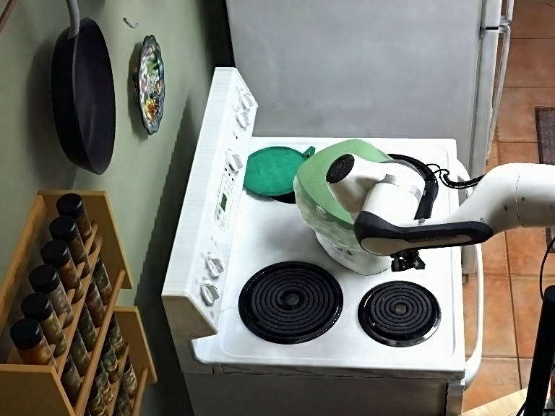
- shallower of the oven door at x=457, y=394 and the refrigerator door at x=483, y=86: the oven door
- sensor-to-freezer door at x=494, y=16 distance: 2.53 m
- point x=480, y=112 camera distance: 2.78 m
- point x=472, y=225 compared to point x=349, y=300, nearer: point x=472, y=225
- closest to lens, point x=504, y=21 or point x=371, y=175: point x=371, y=175
